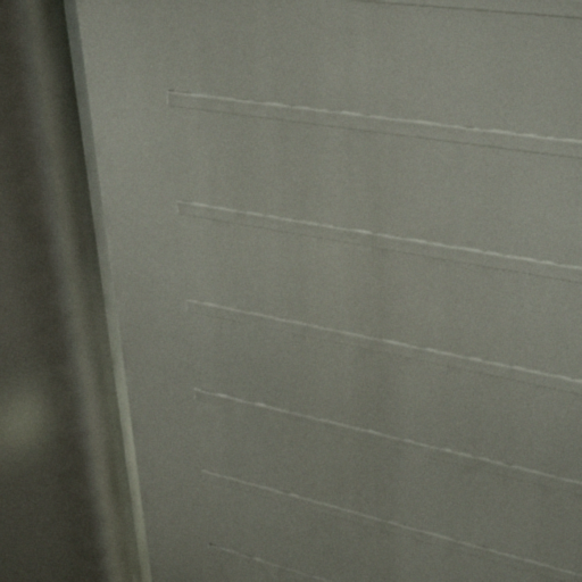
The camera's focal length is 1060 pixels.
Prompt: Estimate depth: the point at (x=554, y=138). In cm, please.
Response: 43.0 centimeters

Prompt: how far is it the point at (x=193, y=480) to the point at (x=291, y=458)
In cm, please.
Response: 7.3 centimeters

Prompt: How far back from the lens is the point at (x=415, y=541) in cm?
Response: 56.6 centimeters

